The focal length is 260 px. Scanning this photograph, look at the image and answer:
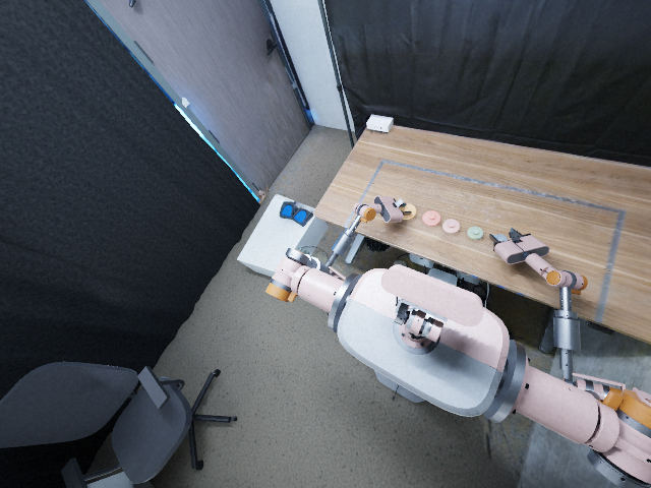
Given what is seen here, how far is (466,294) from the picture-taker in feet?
1.302

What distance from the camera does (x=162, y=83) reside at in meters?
1.650

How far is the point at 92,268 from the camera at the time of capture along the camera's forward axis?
5.392ft

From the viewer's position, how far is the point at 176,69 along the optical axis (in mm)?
1708

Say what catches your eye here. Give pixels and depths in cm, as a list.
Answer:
- white power socket box (374, 119): 158.8 cm

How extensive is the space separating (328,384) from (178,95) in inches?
89.27

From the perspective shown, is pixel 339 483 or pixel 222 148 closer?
pixel 339 483

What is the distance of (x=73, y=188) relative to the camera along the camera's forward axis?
4.686ft

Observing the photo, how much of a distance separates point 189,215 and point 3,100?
42.48 inches

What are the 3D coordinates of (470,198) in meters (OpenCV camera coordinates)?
(0.699, -0.218, 1.259)

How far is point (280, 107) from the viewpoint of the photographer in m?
2.581

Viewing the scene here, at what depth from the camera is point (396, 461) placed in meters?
1.601

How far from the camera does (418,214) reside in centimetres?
129.9

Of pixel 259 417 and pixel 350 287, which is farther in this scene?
pixel 259 417

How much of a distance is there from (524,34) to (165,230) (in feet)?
7.413

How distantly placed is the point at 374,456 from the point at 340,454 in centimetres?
22.2

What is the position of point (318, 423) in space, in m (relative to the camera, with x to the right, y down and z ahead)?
(-0.045, 1.235, 1.796)

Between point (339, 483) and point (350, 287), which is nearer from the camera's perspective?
point (350, 287)
